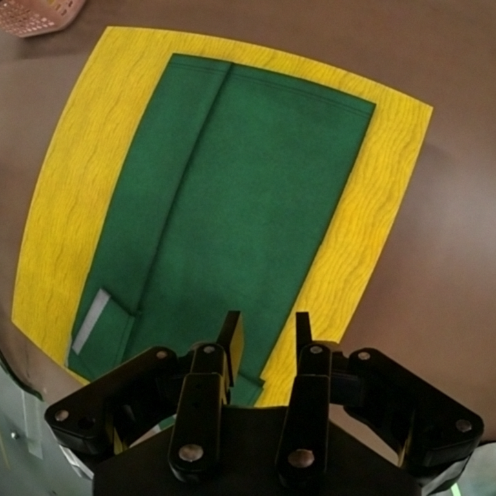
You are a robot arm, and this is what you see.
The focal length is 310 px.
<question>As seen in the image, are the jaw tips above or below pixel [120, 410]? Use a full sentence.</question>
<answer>In the image, the jaw tips are above pixel [120, 410].</answer>
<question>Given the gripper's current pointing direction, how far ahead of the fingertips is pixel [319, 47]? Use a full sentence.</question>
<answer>Along where the gripper points, the separation between its tips and pixel [319, 47] is 23.9 centimeters.</answer>
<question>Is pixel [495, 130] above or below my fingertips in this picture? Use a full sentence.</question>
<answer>Pixel [495, 130] appears above the fingertips in the picture.</answer>
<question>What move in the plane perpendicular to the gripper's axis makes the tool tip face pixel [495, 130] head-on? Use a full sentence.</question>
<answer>To face pixel [495, 130] head-on, the hand should translate 28.3 centimeters to the right and 16.0 centimeters up.</answer>
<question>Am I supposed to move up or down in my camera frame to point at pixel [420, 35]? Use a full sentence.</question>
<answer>In image space, the end effector points at pixel [420, 35] after moving up.</answer>
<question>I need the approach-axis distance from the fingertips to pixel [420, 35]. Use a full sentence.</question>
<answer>The forward offset of pixel [420, 35] from the gripper's fingertips along the gripper's axis is 22.8 centimeters.</answer>
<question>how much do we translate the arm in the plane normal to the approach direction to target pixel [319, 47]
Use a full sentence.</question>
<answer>Relative to where the gripper currently aims, pixel [319, 47] lies 5.4 centimeters to the right and 25.9 centimeters up.</answer>
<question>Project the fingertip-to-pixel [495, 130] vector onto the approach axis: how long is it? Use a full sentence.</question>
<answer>Projected onto the approach axis, the distance from the fingertips to pixel [495, 130] comes to 19.4 centimeters.</answer>
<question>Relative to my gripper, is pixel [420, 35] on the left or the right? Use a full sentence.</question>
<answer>With the gripper as reference, pixel [420, 35] sits to the right.</answer>
